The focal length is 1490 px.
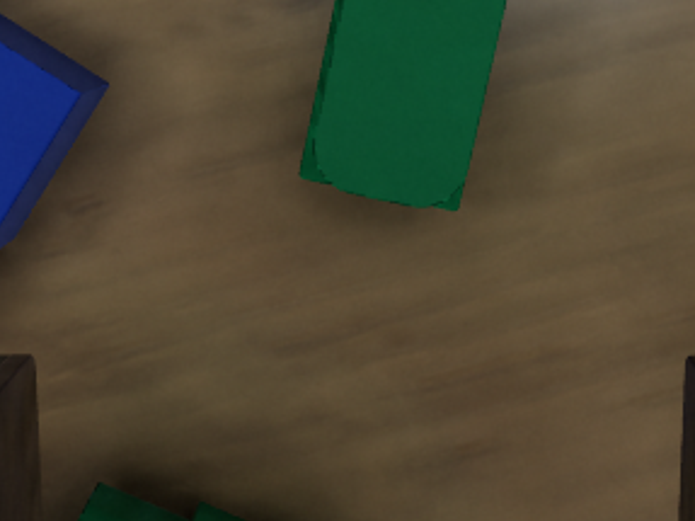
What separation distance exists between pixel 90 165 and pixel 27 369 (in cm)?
17.4

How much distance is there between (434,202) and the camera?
26.3cm

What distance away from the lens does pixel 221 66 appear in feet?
0.981

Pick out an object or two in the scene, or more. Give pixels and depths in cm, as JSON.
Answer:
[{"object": "small green block", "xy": [424, 105], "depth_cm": 26.0}]

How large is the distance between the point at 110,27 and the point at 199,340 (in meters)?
0.066

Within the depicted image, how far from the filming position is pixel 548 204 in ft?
0.993

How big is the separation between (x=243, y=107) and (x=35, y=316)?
0.061 m

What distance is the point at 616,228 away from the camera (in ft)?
0.995

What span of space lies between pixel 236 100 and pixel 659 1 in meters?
0.087

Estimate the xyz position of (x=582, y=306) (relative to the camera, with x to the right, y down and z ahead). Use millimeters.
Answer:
(48, 9, 306)

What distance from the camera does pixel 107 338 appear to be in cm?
30.9

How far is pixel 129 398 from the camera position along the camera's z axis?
311mm

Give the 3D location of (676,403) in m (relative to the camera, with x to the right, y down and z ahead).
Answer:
(0.069, 0.030, 0.309)

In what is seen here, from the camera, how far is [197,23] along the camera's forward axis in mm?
297

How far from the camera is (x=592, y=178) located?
0.302 meters
